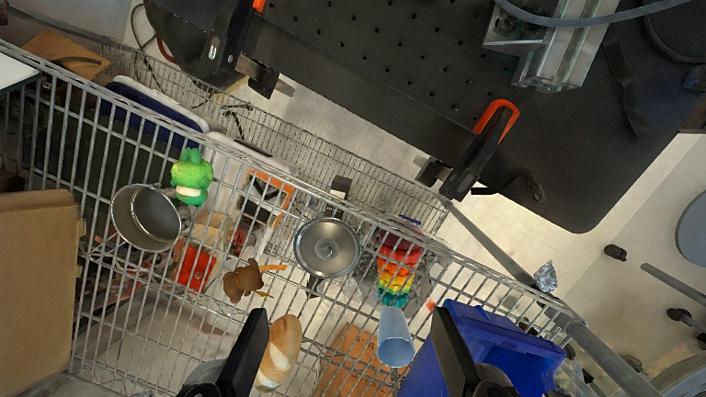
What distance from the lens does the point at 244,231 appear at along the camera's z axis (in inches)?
32.66

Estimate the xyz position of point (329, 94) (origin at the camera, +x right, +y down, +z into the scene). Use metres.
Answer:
(-0.025, -0.113, 0.266)

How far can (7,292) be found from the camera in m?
0.335

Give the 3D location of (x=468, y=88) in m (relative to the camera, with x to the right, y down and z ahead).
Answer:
(0.115, -0.109, 0.245)

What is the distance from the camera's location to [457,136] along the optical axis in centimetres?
26.9

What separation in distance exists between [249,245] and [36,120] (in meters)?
0.576

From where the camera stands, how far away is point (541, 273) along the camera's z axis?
0.395 meters

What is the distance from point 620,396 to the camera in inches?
43.36

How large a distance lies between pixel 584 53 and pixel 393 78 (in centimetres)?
15.2

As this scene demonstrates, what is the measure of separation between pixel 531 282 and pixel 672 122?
0.299 meters

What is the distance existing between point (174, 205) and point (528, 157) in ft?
1.414

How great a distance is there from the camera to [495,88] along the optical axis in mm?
243

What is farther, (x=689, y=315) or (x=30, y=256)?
(x=689, y=315)

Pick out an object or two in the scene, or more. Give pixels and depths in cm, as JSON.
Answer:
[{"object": "round silver kitchenware", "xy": [331, 236], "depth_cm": 34.6}, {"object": "silver pot", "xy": [145, 227], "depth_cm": 36.4}, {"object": "green plush toy", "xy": [192, 180], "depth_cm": 31.1}]

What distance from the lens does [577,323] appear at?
0.350 m

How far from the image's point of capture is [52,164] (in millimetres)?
789

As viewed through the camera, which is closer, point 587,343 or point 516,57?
point 516,57
